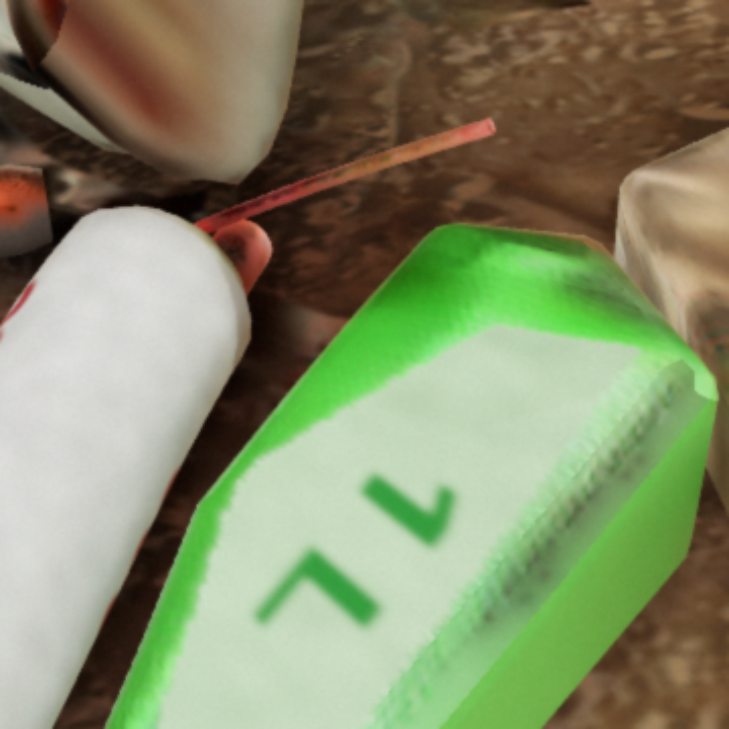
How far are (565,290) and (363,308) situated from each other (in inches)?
1.77

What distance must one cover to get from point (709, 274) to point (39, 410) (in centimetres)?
16.0

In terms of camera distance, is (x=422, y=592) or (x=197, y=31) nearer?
(x=422, y=592)

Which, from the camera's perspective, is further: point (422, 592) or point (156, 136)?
point (156, 136)

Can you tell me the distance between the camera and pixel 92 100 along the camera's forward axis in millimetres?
451

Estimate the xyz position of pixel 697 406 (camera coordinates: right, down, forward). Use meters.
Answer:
(0.066, 0.008, 0.339)

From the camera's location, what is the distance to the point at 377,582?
1.041 feet

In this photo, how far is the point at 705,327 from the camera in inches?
15.39

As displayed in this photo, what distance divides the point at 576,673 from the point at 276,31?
196mm

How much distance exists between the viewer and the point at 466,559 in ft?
1.041

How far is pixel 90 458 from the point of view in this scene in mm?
356

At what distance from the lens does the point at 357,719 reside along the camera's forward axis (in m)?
0.297

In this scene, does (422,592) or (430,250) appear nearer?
(422,592)

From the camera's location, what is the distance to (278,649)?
0.311 meters

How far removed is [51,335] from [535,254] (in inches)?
4.32

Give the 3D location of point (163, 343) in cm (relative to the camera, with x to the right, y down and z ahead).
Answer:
(-4.6, -0.5, 38.4)

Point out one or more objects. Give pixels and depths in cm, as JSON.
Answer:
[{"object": "white spray can", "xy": [41, 543], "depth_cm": 33.8}]

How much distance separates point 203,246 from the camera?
407 millimetres
